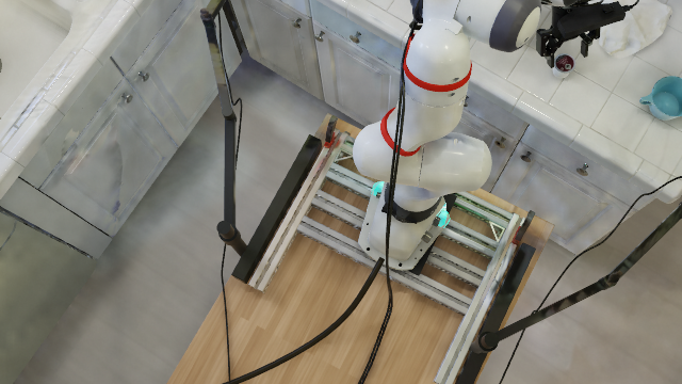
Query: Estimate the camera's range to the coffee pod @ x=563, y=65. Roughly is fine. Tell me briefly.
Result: Roughly 1.8 m from the viewpoint.
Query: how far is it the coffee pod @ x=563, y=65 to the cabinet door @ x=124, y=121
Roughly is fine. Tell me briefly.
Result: They're about 1.2 m apart.
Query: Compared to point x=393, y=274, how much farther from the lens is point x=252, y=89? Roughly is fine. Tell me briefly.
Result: Around 1.1 m, I think.
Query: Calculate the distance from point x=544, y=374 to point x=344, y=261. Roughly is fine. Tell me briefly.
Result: Just about 1.1 m.
